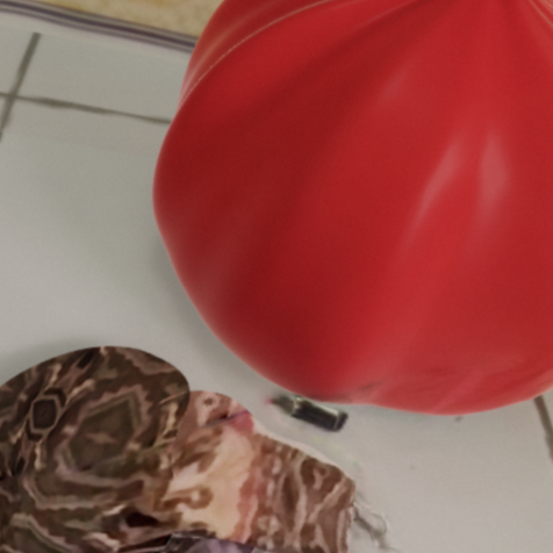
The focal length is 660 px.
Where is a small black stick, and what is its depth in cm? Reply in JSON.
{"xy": [303, 406], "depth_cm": 30.5}
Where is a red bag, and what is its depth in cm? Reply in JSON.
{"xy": [380, 244], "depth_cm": 23.6}
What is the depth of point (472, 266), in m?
0.257
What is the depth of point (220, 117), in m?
0.273
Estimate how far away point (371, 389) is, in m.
0.289
